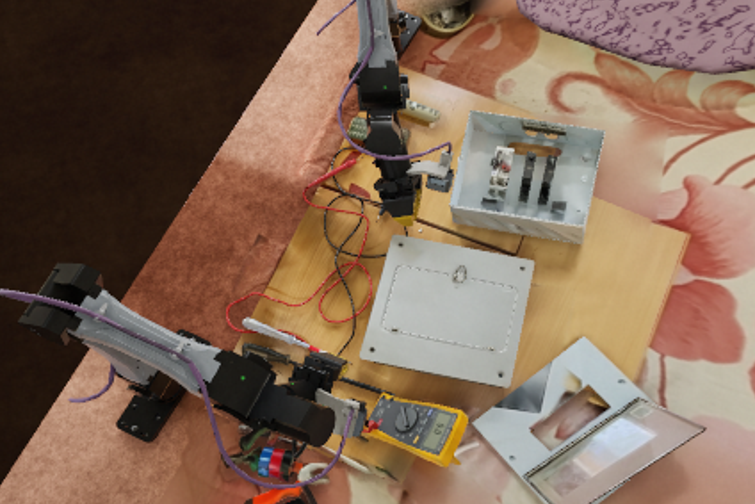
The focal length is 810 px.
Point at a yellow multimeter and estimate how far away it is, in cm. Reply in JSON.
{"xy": [438, 440], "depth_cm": 127.4}
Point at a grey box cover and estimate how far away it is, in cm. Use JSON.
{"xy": [435, 330], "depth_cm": 140.4}
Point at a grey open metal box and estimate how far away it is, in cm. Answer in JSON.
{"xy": [542, 209], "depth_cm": 155.6}
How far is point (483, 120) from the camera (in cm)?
156.8
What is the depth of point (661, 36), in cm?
161.0
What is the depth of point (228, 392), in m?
1.039
